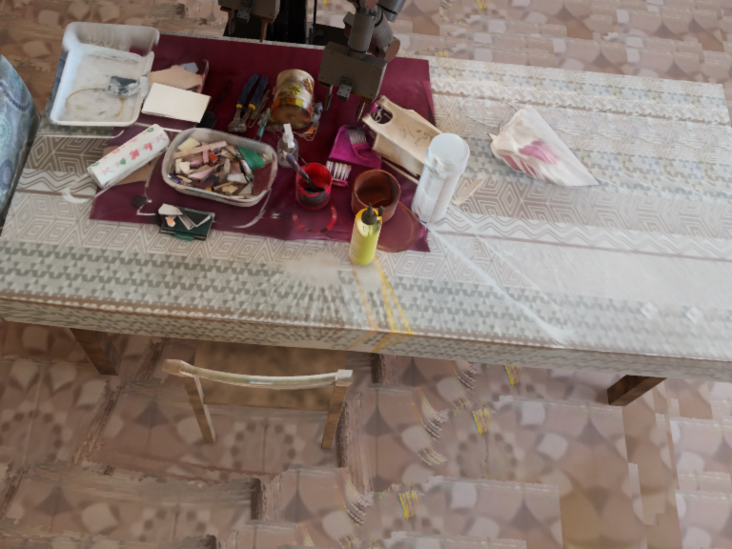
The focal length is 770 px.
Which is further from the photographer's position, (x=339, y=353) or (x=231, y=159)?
(x=339, y=353)

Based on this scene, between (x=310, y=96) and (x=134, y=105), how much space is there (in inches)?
19.37

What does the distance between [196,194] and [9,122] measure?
0.520 meters

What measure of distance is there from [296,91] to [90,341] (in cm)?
97.5

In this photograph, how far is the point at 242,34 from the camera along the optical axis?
2.807 meters

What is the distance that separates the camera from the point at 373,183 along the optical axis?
2.087 meters

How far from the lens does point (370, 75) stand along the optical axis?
5.773 ft

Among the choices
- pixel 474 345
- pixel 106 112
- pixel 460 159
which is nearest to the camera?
pixel 460 159

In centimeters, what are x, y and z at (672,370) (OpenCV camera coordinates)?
(83.5, 26.1, 208.6)

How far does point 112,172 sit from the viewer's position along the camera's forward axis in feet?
6.525

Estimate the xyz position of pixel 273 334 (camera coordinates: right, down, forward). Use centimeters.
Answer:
(-24.1, 15.5, 198.7)

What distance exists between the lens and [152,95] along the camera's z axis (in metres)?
2.114

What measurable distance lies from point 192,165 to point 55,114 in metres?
0.400

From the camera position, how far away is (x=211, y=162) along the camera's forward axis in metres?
2.076

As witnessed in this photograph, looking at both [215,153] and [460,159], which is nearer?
[460,159]

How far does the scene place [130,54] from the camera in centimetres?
222.1

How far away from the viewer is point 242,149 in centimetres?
207.2
